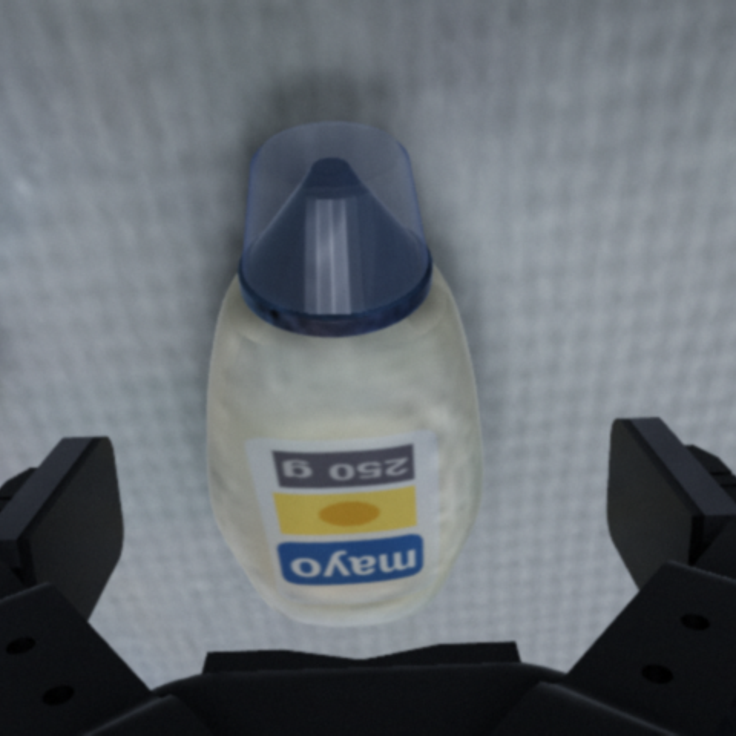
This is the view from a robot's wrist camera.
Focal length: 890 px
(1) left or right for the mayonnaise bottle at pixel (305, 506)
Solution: left
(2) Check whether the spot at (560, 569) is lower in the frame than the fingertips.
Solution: yes
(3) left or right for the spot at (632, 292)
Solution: right
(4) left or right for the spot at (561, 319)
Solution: right
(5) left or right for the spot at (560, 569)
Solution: right
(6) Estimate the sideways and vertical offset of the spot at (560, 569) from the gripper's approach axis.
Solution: right by 71 mm, down by 106 mm
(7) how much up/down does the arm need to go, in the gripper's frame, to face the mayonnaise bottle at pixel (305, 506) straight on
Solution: down by 41 mm
